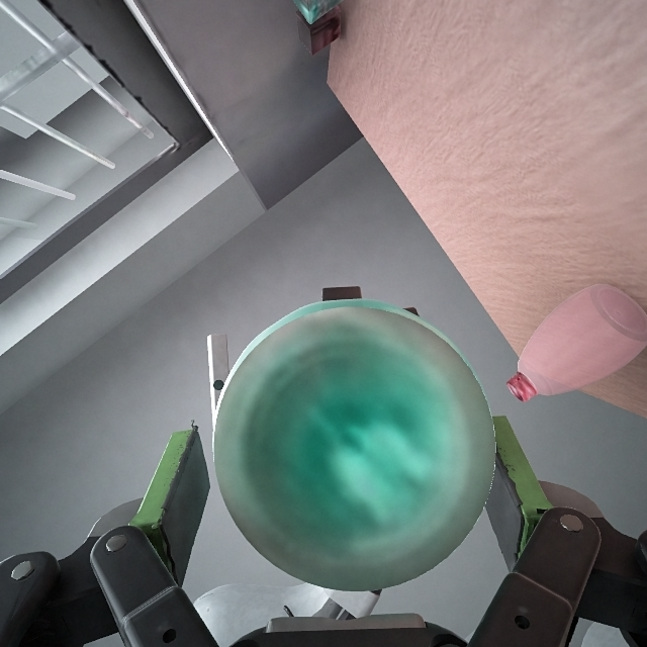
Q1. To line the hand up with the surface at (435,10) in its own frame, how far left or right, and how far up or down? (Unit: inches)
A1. right: 3.6; up: 6.6

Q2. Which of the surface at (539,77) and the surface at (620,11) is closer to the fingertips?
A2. surface at (620,11)

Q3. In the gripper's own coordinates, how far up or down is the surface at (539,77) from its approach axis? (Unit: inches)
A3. up: 4.5

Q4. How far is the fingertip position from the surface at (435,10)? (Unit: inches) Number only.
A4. 16.3

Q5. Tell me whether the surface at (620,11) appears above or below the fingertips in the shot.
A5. above

